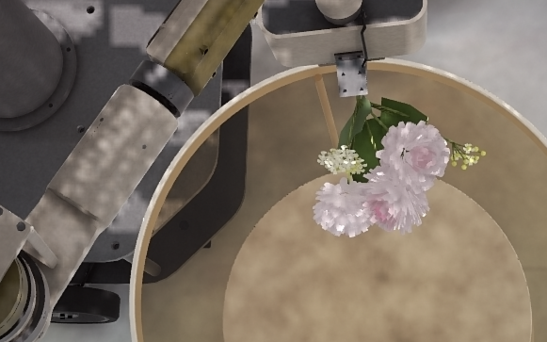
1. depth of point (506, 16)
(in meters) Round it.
about 1.9m
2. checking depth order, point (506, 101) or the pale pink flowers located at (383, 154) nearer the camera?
the pale pink flowers located at (383, 154)
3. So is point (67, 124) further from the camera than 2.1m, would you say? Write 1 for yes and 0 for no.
0
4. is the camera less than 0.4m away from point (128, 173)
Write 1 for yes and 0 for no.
0
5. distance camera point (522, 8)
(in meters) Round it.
about 1.9m
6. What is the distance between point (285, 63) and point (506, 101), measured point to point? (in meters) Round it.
about 0.9m
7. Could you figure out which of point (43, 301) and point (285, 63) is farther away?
point (285, 63)
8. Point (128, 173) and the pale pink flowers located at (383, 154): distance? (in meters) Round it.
about 0.3m
